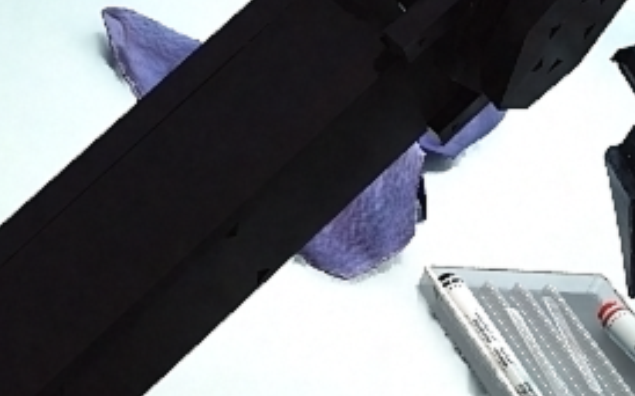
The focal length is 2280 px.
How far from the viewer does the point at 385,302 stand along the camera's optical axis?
1.068 metres

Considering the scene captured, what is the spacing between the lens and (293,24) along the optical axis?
602 mm

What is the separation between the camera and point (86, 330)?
0.579 meters

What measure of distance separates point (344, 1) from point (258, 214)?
2.39 inches

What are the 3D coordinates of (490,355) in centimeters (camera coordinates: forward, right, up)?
(104.2, 7.9, -7.2)

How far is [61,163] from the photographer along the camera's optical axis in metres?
1.042

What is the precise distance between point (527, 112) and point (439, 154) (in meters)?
0.106

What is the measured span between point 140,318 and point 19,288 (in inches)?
1.25

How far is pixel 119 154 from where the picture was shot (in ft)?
1.957

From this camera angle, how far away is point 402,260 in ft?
3.626

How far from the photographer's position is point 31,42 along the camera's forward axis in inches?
43.91

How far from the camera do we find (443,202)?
1.169m

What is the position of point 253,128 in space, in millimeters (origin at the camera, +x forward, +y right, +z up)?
(592, -16, 18)

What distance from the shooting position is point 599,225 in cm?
122.5

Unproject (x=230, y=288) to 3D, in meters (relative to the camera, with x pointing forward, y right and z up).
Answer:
(0.608, -0.023, -0.024)
